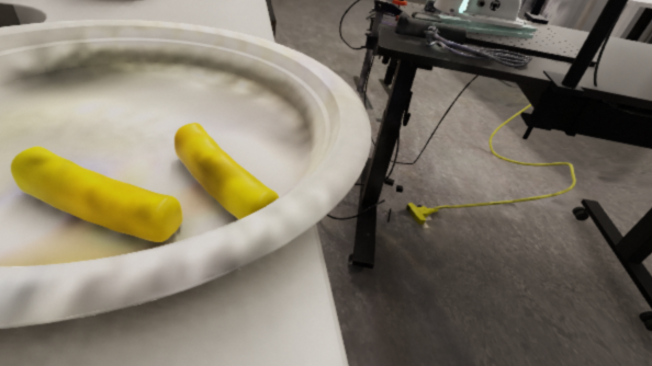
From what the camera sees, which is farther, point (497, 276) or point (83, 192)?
point (497, 276)

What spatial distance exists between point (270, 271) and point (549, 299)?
1419 mm

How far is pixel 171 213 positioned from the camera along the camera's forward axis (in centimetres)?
10.0

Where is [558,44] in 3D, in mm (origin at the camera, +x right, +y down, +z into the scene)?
(590, -353, 895)

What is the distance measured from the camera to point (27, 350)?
78mm

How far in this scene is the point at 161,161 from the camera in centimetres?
13.2

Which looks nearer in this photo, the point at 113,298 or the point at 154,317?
the point at 113,298

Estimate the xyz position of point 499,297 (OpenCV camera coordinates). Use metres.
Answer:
(0.590, 0.389, 1.198)

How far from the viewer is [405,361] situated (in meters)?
0.981

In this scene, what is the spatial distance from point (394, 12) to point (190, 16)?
0.695 m

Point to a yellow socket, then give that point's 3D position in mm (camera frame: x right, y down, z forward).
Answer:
[418,216], at (373, 135, 1416)

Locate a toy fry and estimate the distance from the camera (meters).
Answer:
(48, 173), 0.101 meters

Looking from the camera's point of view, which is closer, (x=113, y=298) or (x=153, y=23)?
(x=113, y=298)

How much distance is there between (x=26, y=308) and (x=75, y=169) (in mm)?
54

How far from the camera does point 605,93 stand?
694 millimetres

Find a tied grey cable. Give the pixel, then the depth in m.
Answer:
(507,57), 0.719 m

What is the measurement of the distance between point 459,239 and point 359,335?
0.607m

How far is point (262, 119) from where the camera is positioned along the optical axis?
16.6 cm

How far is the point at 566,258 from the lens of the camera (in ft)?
4.575

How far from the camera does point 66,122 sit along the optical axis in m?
0.143
